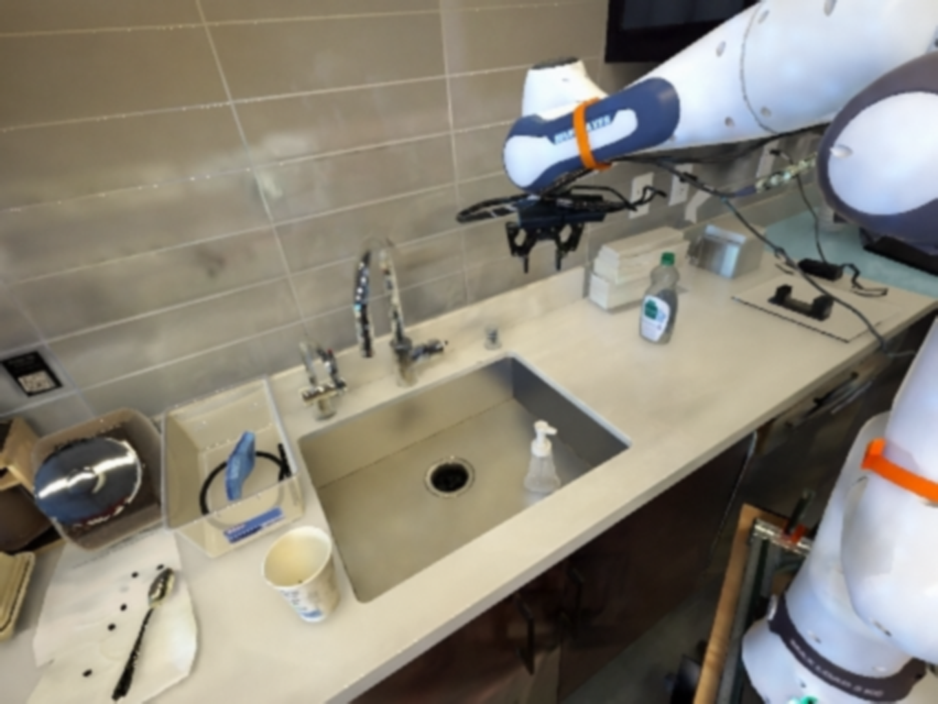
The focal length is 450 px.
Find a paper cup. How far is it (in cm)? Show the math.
Position in the image: (284, 556)
Endpoints: (278, 539), (340, 601)
Size in the image = √((340 - 278)² + (601 - 539)²) = 88 px
Actual size ≈ 12.9 cm
Distance = focal length × actual size / size in the image = 450 × 12.9 / 88 = 66.0 cm
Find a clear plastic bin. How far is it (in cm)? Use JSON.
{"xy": [206, 446], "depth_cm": 93.4}
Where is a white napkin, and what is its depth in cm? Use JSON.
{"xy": [171, 657], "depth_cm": 60.5}
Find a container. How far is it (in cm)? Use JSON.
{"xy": [143, 508], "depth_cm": 72.2}
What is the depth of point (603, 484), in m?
0.78
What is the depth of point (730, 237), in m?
1.34
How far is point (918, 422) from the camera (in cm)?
34.3
